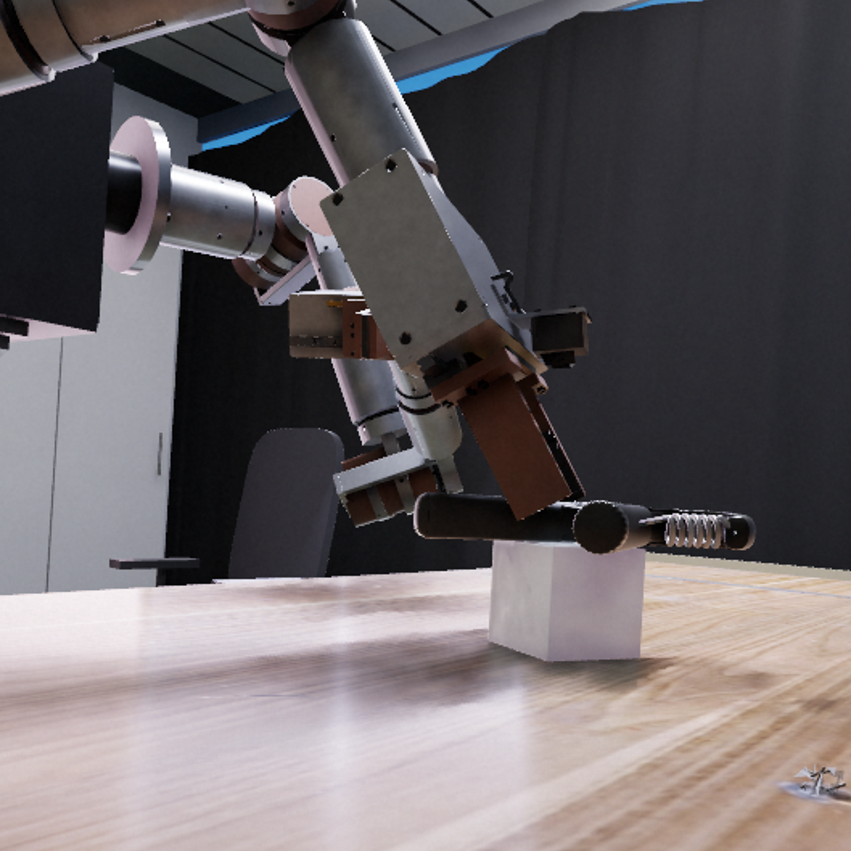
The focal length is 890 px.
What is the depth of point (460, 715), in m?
0.293
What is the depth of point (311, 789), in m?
0.213
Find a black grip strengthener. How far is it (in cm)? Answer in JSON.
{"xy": [452, 520], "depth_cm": 41.6}
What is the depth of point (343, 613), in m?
0.513
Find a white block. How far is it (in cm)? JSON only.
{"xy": [581, 615], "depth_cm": 40.1}
